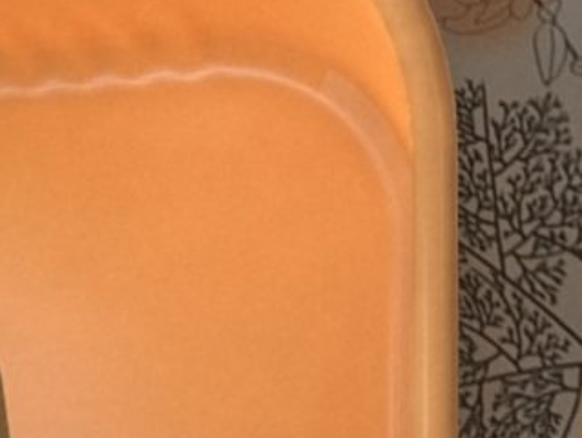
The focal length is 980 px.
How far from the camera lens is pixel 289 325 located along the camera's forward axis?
0.632 feet

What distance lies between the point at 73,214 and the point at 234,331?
4.4 cm

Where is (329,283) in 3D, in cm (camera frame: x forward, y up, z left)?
(19.2, -1.3, -0.8)

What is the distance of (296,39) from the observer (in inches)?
7.53

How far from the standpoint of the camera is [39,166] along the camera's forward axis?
0.214 meters

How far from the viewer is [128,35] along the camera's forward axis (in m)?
0.201

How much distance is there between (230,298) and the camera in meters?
0.197

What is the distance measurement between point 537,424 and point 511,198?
4.3 cm

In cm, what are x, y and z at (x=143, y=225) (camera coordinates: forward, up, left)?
(20.5, -0.1, 3.1)

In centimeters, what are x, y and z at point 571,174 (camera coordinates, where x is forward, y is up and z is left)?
(18.5, 0.8, -5.3)

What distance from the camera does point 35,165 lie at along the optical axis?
0.214 m

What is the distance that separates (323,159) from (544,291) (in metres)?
0.050

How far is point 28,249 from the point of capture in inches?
8.33

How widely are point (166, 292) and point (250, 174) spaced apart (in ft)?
0.097

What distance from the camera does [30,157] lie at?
21.5 centimetres

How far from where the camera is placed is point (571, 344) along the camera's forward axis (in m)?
0.181
